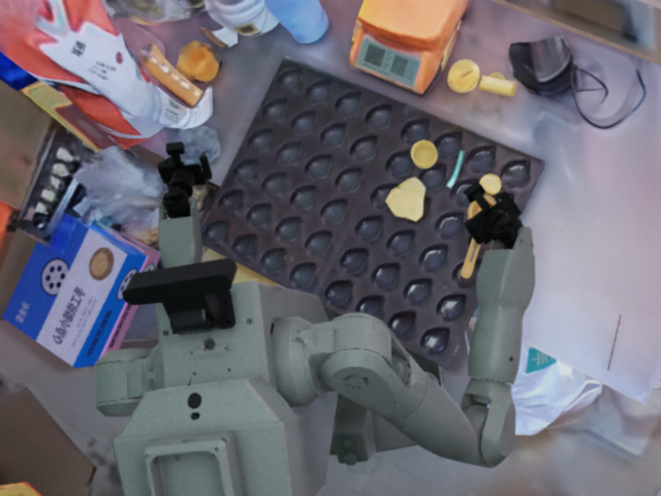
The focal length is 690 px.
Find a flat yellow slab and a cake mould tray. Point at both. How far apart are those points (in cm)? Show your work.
Flat yellow slab: pixel (408, 207), depth: about 186.8 cm
Cake mould tray: pixel (317, 156), depth: about 196.9 cm
Gap across the image: about 28.8 cm
Depth gap = 196.9 - 186.8 = 10.1 cm
Straight-line distance = sqrt(gap across the image^2 + depth gap^2) = sqrt(28.8^2 + 10.1^2) = 30.5 cm
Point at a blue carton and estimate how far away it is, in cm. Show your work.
Pixel: (51, 286)
Edges: (47, 349), (103, 229)
Apparent size = sqrt((103 - 47)^2 + (349 - 229)^2) = 132 px
Physical size: about 42.0 cm
Depth = focal length * physical size / apparent size = 690 * 42.0 / 132 = 219.5 cm
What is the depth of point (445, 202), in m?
1.86
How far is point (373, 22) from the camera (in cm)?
189.6
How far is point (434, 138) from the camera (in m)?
1.89
